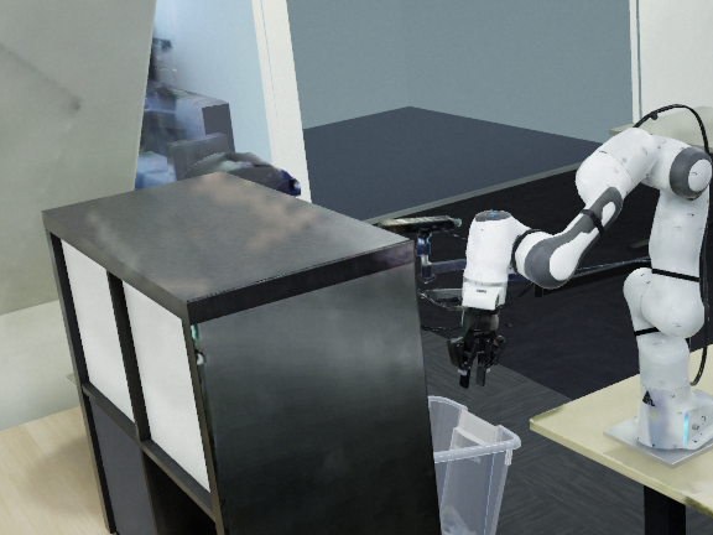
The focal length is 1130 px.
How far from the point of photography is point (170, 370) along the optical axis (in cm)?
189.0

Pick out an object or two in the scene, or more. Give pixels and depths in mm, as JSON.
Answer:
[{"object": "shelf cabinet", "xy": [190, 351], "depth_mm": 1699}]

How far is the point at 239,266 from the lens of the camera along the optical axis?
1.80 metres

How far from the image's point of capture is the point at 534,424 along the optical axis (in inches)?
110.22

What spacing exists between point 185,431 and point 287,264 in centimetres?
35.5

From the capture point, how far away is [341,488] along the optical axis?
187.6 cm

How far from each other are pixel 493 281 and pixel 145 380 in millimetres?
688

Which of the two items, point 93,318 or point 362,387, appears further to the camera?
point 93,318

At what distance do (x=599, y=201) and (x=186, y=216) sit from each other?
80.3 centimetres

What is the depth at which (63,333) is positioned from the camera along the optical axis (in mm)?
3319

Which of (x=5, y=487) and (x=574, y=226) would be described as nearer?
(x=574, y=226)

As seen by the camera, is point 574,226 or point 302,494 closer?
point 302,494

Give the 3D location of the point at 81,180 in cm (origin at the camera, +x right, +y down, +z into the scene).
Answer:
(-70.8, -22.4, 291.7)

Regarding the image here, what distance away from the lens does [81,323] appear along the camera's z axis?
232.0 centimetres

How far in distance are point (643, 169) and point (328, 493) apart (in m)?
0.95

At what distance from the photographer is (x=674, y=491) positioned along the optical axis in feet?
8.01

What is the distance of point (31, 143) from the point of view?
2.72 metres

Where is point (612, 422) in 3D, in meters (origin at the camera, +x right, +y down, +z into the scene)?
(0.625, 0.380, 2.755)
